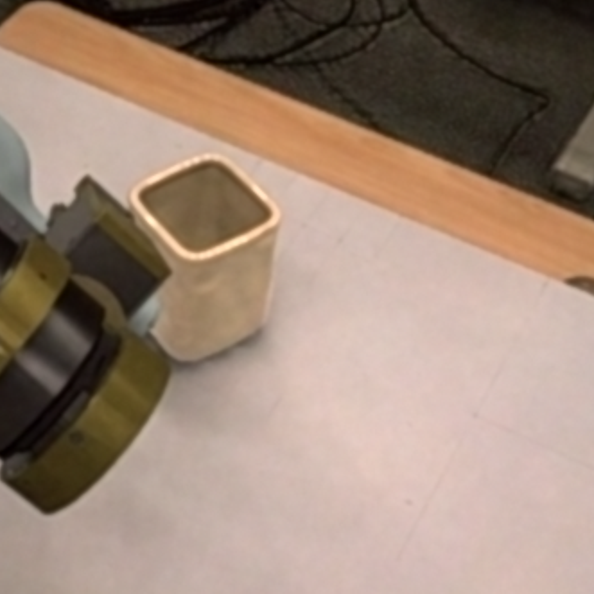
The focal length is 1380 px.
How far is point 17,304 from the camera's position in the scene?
1.287ft

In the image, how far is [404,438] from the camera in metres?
0.912

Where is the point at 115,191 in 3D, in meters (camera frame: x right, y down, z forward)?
(-0.136, -0.080, 1.040)

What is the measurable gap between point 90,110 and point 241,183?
241mm

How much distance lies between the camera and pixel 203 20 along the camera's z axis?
7.603ft

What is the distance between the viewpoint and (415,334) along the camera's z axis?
976 mm

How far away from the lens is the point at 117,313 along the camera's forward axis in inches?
20.11

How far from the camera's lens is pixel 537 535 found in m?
0.871

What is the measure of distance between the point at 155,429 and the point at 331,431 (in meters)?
0.116

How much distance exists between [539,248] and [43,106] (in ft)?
1.321

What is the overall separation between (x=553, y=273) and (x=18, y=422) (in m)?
0.720

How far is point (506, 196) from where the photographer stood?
1.114 meters

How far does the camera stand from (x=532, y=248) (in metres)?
1.077

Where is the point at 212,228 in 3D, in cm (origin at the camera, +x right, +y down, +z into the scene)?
(-5.9, -4.7, 96.4)

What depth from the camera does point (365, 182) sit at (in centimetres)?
110.7

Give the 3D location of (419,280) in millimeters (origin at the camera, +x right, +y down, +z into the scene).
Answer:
(88, -11, 1012)

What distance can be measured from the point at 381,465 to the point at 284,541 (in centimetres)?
8.9
